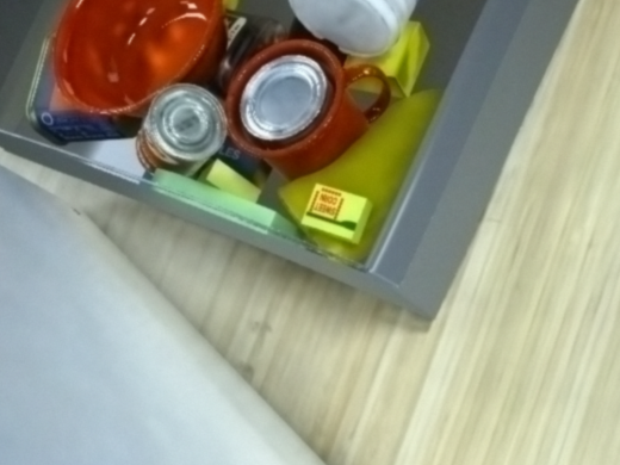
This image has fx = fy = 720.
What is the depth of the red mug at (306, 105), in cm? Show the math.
Physical size ≈ 9.4 cm
Endpoints: (256, 55), (349, 147)
Size in the image = √((349 - 256)² + (147 - 55)²) = 131 px
Distance from the camera = focal length × physical size / size in the image = 720 × 9.4 / 131 = 51.7 cm
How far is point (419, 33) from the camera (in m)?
0.54
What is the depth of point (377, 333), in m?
0.51
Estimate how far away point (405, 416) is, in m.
0.49
